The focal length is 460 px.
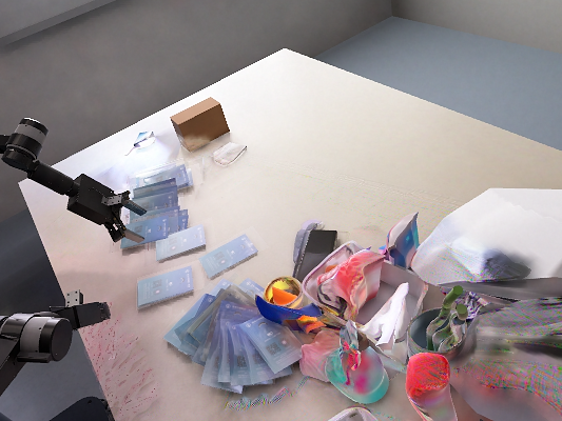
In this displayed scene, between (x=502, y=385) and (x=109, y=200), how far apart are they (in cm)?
94.1

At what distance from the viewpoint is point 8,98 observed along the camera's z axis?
8.548 feet

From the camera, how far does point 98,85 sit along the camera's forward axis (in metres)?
2.843

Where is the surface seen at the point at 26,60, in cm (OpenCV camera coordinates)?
(-140.1, -82.8, 257.0)

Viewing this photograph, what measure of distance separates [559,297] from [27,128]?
1.080 metres

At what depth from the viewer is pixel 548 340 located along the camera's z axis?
653 millimetres

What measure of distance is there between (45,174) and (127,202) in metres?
0.234

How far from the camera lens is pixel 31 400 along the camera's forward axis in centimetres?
186.7

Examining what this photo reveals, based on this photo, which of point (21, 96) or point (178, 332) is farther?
point (21, 96)

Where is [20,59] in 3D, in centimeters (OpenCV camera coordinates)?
(-142.5, -82.8, 255.1)

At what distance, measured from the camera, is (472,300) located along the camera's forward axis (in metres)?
0.789

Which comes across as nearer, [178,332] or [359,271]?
[359,271]

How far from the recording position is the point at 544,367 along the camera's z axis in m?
0.633

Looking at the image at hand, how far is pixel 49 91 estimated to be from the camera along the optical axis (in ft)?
8.866

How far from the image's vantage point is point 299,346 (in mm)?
909

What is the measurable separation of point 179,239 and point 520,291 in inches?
32.40

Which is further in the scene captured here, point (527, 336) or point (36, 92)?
point (36, 92)
